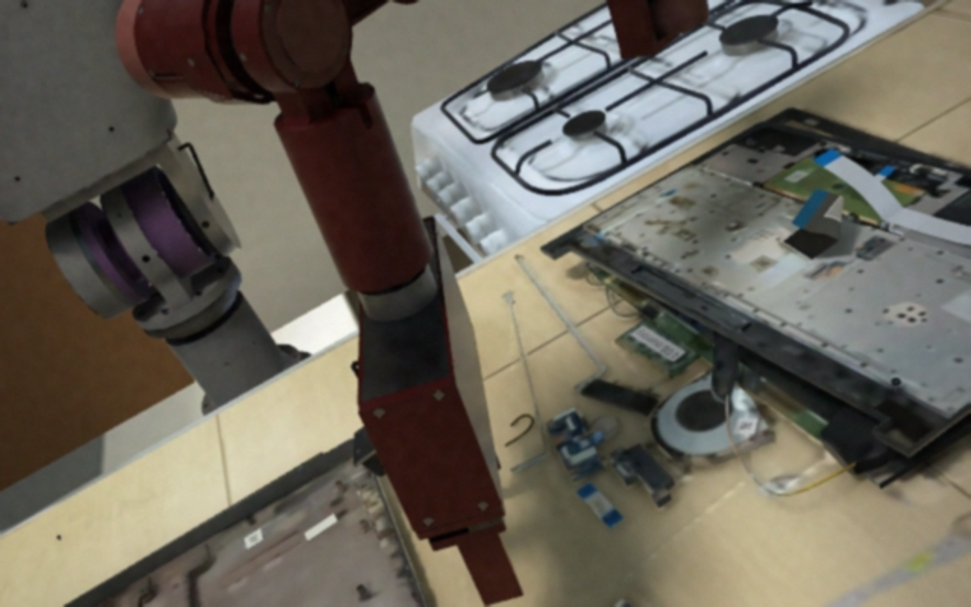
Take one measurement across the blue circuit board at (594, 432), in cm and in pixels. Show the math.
Actual size ≈ 4.4 cm
Endpoints: (558, 451), (617, 422)
Apparent size = √((617 − 558)² + (451 − 422)²) = 66 px
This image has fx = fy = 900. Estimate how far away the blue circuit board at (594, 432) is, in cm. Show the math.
Distance from the camera = focal length × actual size / apparent size = 900 × 4.4 / 66 = 60.0 cm
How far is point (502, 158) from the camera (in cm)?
122.6
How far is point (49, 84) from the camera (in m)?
0.813
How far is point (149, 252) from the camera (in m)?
0.926
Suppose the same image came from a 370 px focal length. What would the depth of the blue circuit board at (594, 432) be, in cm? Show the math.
Distance from the camera = focal length × actual size / apparent size = 370 × 4.4 / 66 = 24.7 cm
